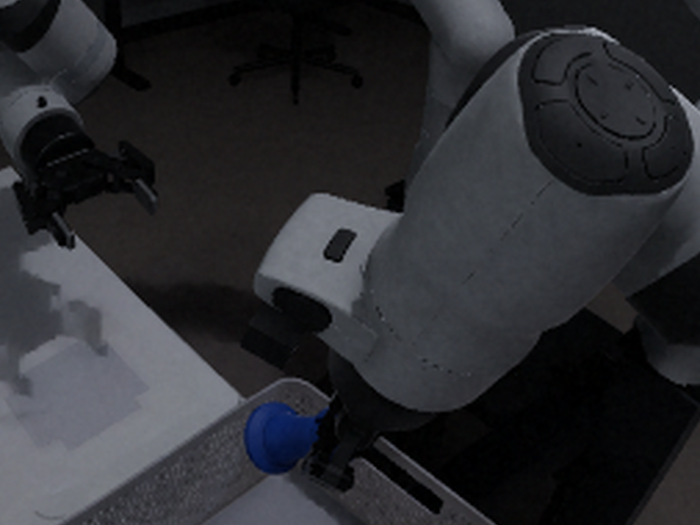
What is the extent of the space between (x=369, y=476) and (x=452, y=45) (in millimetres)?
622

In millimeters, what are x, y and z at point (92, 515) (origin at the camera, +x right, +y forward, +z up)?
(-214, 527, -203)

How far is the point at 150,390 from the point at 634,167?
0.68 metres

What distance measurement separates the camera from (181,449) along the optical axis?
0.58 metres

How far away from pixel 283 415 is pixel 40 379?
41.9 cm

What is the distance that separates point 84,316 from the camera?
0.88 meters

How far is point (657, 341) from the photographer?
941 mm

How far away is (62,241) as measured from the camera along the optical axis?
63.4 centimetres

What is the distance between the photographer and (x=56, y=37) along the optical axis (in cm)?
70.8

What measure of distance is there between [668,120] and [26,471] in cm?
70.2

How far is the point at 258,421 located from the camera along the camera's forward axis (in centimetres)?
52.2

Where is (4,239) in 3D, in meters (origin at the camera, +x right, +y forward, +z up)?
(-0.536, 1.007, 0.048)

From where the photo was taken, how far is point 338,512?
0.67 metres

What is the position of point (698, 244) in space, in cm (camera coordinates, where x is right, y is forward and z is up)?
(15.2, 28.3, 1.1)

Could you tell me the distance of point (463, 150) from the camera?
0.778ft

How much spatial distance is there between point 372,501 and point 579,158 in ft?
1.64

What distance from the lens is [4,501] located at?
2.126 ft
